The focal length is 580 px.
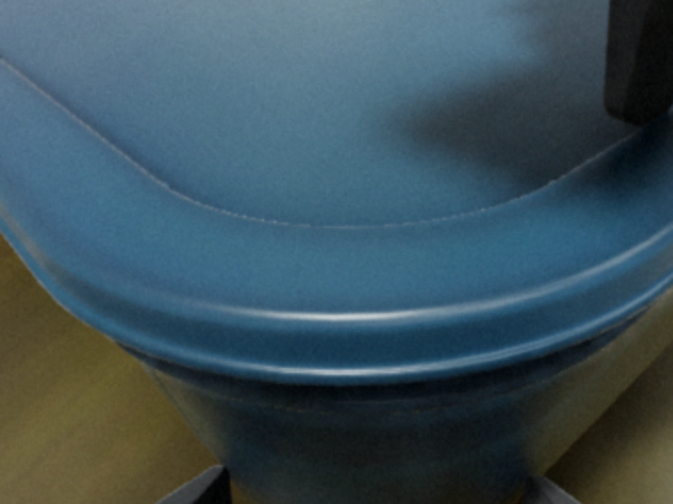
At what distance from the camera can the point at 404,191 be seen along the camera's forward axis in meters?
0.076

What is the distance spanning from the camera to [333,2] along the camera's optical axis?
5.92 inches

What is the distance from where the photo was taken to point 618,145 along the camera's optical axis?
0.241 feet

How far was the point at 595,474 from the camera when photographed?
5.18 inches

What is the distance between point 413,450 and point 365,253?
3.2 cm

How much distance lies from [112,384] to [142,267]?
110 millimetres

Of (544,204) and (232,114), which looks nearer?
(544,204)

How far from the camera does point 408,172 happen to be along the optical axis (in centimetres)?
8.0

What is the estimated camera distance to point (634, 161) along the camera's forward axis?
7.0cm

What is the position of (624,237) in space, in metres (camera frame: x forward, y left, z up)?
(0.058, -0.030, 0.001)

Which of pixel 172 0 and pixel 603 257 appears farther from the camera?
pixel 172 0

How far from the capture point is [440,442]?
75 mm

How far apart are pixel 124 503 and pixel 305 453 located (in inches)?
2.93

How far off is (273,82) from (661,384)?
130mm

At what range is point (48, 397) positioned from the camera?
15.6 cm

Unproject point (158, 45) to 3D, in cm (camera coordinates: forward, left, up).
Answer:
(13.1, 3.7, 4.3)
